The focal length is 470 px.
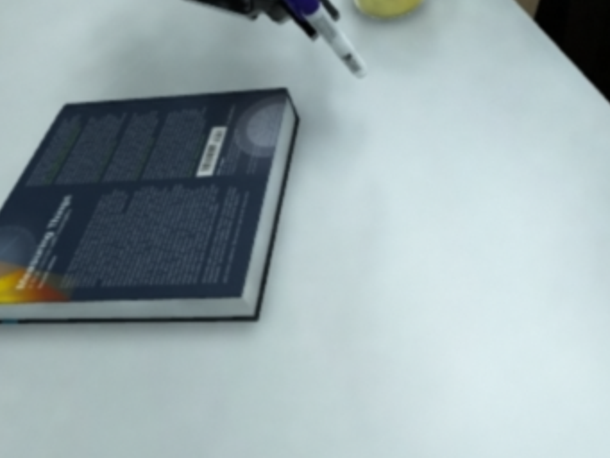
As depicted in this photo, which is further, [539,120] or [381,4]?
[381,4]

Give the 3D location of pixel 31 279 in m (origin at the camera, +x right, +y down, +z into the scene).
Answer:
(-0.200, 0.033, 0.421)

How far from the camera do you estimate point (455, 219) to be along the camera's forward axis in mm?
386

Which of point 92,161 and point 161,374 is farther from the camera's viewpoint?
point 92,161

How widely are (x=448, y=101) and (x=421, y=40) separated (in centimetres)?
10.1

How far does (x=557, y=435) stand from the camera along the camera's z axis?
298 mm

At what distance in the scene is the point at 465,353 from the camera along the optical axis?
1.108 feet

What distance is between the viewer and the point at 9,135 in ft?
1.96

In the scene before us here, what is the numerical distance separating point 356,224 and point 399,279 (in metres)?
0.06

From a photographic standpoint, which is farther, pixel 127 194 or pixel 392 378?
pixel 127 194

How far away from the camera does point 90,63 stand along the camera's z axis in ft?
2.07

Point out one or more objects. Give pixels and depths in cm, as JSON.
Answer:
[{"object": "dark blue book", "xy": [118, 245], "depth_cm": 41.4}, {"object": "white marker", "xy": [322, 22], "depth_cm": 32.4}]

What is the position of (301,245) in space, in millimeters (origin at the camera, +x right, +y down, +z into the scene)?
(1, 12, 419)

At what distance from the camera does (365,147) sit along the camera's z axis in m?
0.45

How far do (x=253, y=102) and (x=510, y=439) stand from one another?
13.53 inches

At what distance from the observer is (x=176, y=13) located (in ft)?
2.12

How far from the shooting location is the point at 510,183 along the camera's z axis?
386mm

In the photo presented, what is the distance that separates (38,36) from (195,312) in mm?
514
